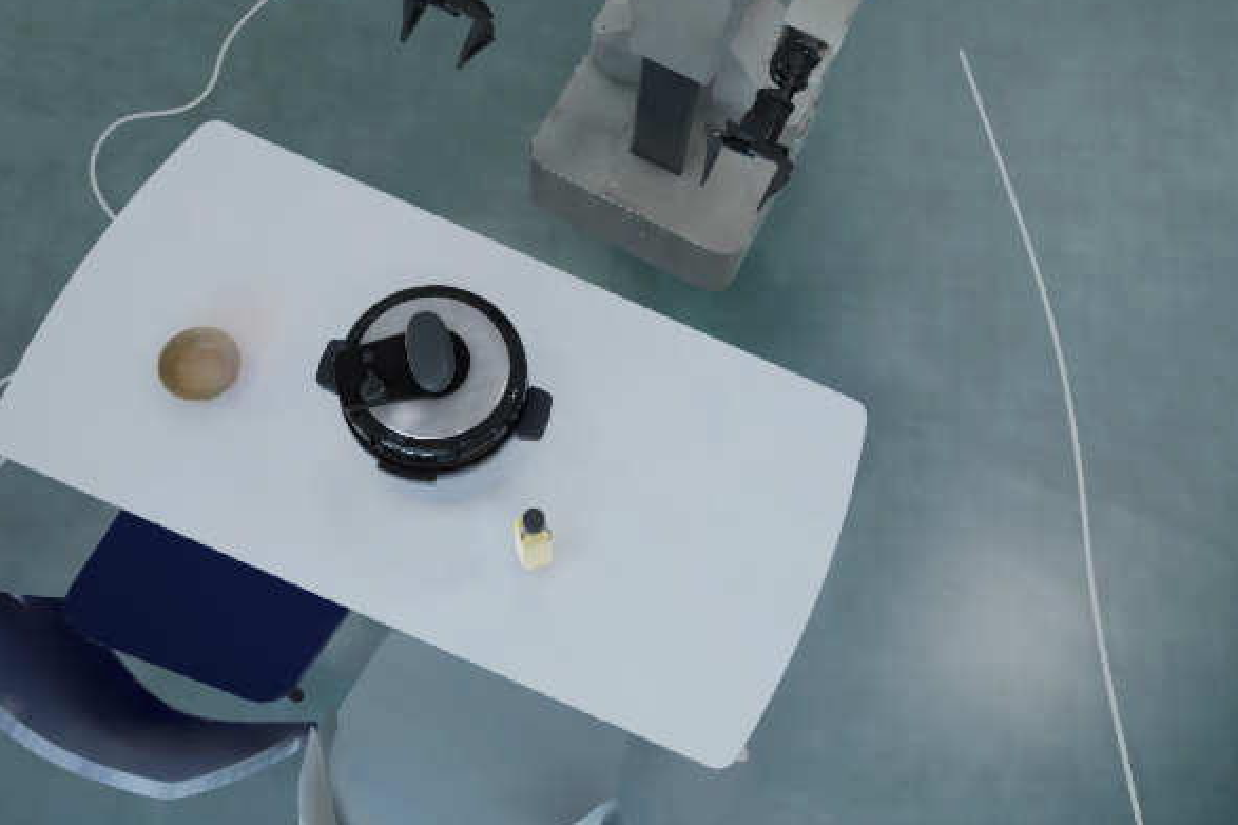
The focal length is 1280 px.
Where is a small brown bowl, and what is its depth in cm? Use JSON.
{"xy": [199, 372], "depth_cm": 191.2}
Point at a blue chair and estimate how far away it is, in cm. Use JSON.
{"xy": [28, 661], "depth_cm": 193.0}
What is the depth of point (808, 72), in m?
1.902
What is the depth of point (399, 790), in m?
2.047
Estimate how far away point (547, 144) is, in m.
2.708
